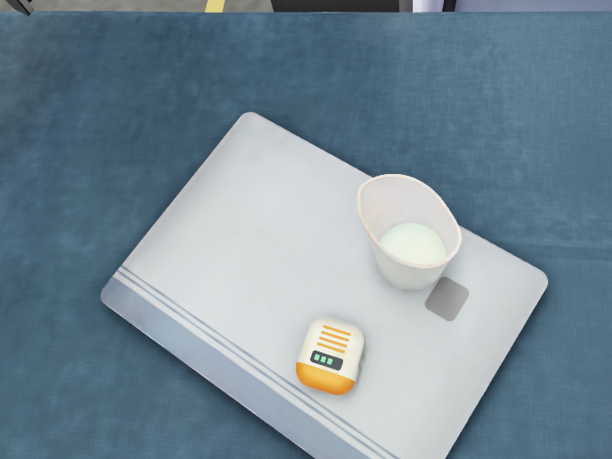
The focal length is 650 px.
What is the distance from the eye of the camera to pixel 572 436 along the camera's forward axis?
0.460 meters

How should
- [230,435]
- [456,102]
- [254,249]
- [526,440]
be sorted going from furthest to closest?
[456,102] > [254,249] > [230,435] > [526,440]

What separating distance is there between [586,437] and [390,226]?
0.209 metres

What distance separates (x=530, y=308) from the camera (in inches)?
19.11

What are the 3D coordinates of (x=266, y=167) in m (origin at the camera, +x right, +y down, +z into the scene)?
(-0.034, -0.053, 0.566)

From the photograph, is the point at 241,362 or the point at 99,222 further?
the point at 99,222

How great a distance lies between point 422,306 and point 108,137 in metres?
0.335

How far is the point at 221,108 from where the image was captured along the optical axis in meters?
0.614

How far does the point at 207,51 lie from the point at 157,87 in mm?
59

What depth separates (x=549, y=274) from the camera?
506 millimetres

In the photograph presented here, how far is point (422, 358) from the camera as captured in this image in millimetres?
484

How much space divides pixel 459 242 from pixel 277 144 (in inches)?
8.12

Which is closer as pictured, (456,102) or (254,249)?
(254,249)

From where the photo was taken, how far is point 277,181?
1.835 ft

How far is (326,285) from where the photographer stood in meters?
0.517

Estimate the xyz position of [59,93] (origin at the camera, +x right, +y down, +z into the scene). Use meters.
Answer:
(-0.242, -0.133, 0.650)

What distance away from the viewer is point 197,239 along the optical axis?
0.550 metres

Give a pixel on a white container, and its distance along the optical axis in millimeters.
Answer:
(426,229), 515 millimeters
